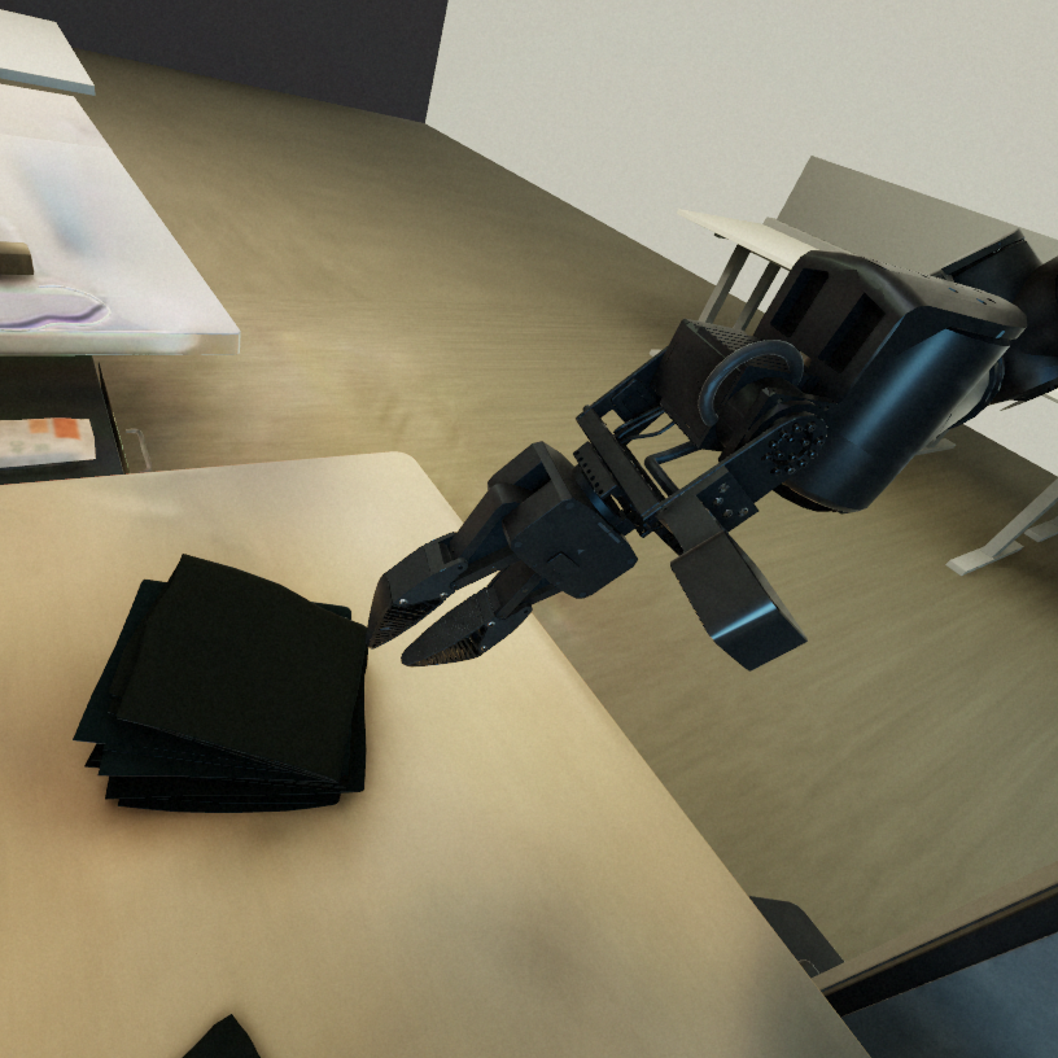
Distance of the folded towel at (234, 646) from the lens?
~46.6 cm.
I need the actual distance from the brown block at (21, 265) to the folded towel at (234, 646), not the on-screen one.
~81.5 cm.
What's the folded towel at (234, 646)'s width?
~17.2 cm.
